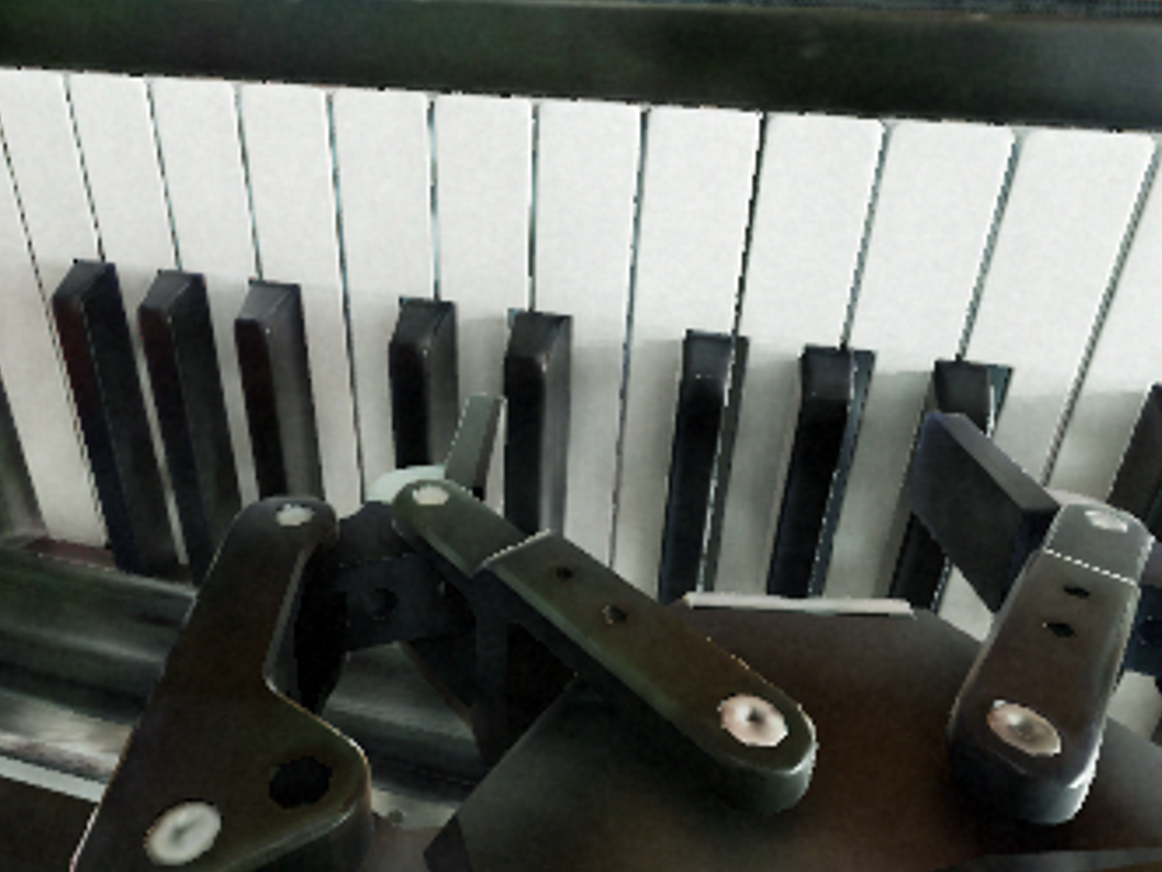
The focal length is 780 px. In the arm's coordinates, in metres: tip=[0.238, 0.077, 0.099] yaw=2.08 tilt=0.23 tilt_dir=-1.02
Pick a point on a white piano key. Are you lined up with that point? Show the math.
White piano key: at (691, 176)
Spot straight below the gripper: (706, 369)
Gap right in the picture ~ -0.008 m
Gap up in the picture ~ 0.051 m
Picture right, in the arm's axes = (cos(yaw), sin(yaw)) = (cos(2.08), sin(2.08)) = (-0.487, 0.873)
Picture up, in the arm's axes = (-sin(yaw), cos(yaw)) = (-0.873, -0.487)
Move = gap right * picture right + gap up * picture up = -0.008 * (-0.487, 0.873) + 0.051 * (-0.873, -0.487) = (-0.041, -0.032) m
New position = tip + move = (0.238, 0.077) + (-0.041, -0.032) = (0.197, 0.045) m
Distance to move = sqrt((-0.041)**2 + (-0.032)**2) = 0.052 m
Lined up (within 0.02 m)? 0.052 >= 0.02, so no
